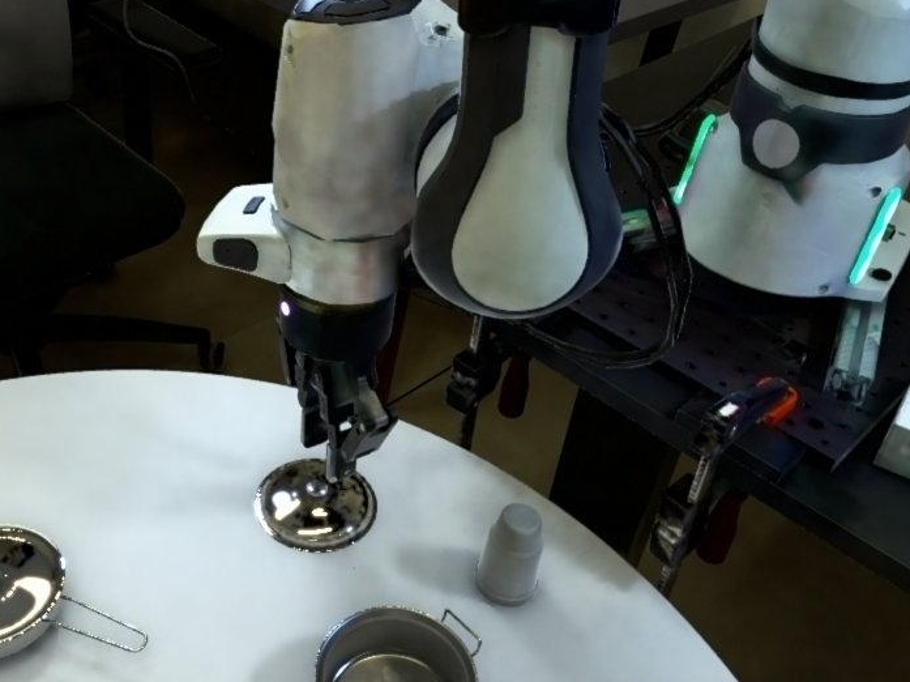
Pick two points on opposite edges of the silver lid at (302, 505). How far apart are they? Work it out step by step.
Real size ≈ 9.5 cm
Edge pixels: (254, 505), (376, 505)
Apparent size = 376 − 254 = 122 px
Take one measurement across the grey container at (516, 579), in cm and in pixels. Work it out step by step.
Real size ≈ 4.0 cm
Edge pixels: (484, 545), (540, 564)
Apparent size = √((540 − 484)² + (564 − 545)²) = 59 px
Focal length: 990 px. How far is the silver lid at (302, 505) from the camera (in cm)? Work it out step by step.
Distance from the camera = focal length × real size / apparent size = 990 × 9.5 / 122 = 77.1 cm
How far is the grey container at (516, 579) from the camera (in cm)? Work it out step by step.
Distance from the camera = focal length × real size / apparent size = 990 × 4.0 / 59 = 67.1 cm
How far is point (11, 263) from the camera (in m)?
1.469
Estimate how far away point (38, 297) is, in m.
1.913
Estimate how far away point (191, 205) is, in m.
2.457
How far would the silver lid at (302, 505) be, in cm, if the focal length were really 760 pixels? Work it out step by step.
Distance from the camera = focal length × real size / apparent size = 760 × 9.5 / 122 = 59.2 cm
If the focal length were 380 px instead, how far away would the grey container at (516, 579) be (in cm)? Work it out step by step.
Distance from the camera = focal length × real size / apparent size = 380 × 4.0 / 59 = 25.8 cm
